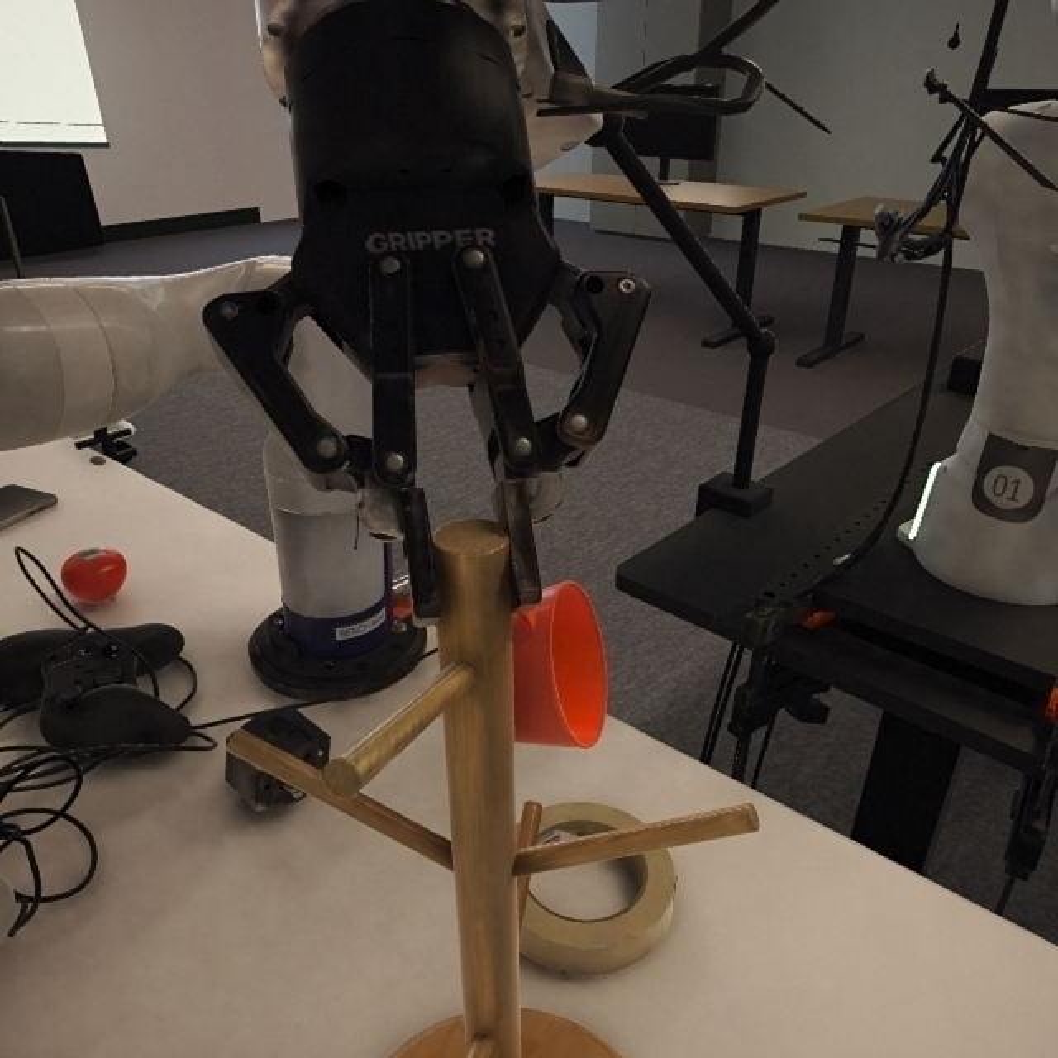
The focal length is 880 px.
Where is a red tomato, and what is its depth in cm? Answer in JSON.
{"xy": [100, 564], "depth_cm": 86.5}
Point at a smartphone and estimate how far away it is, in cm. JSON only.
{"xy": [23, 501], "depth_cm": 107.4}
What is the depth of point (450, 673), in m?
0.244
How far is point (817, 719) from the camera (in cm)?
86.8
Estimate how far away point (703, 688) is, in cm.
195.4
